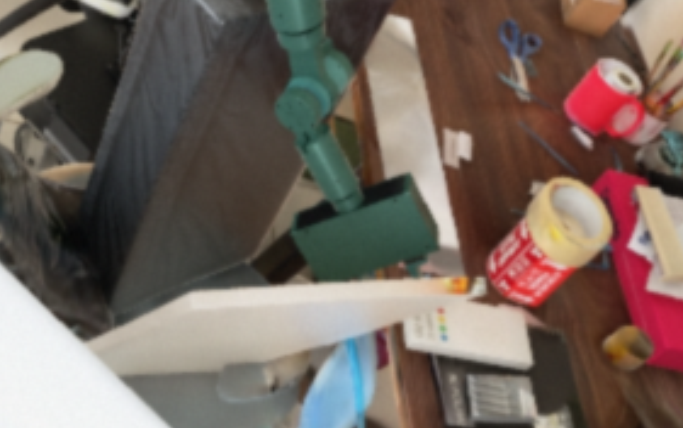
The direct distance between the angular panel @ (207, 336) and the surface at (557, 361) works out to 49 centimeters.
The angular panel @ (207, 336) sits 118 centimeters from the camera.
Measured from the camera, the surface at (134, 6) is 219 centimeters away.
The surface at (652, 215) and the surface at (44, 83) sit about 90 centimeters from each other.
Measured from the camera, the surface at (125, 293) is 150 centimeters away.
